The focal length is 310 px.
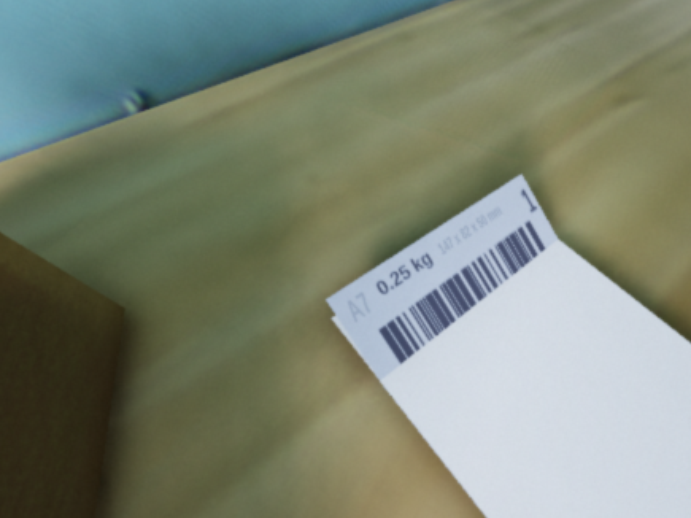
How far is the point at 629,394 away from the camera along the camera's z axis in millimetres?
63

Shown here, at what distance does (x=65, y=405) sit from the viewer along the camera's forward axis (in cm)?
7.0

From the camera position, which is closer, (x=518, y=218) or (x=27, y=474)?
(x=27, y=474)

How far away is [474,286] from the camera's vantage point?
0.084m

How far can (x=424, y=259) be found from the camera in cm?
8.4

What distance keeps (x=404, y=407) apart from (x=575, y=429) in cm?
4.2

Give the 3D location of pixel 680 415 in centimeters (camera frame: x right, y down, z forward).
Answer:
(8.7, 4.0, 5.8)

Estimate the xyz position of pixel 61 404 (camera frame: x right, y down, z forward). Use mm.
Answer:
(-54, 31, 69)

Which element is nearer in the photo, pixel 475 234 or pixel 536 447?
pixel 536 447

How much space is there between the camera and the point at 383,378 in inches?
2.92

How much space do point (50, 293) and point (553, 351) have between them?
0.391 feet

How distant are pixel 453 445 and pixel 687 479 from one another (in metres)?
0.055

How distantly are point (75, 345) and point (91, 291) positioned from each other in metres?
0.015

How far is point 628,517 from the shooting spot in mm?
49

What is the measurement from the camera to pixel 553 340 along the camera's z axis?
0.074 metres

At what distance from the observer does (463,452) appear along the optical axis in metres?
0.062

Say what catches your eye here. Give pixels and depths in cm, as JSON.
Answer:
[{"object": "white printed shipping label", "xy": [402, 316], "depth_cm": 7.9}]
